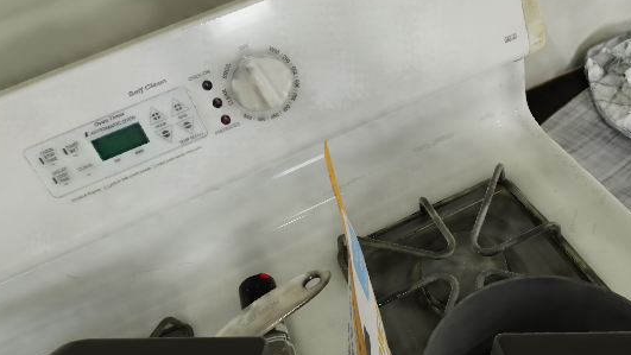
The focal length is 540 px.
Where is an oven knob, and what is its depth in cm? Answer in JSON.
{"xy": [264, 78], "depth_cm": 46.9}
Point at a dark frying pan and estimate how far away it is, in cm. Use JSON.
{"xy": [273, 312], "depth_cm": 42.4}
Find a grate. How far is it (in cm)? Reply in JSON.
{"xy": [427, 205], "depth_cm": 57.5}
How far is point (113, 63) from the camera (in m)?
0.454
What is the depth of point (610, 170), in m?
0.809
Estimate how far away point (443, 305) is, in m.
0.543
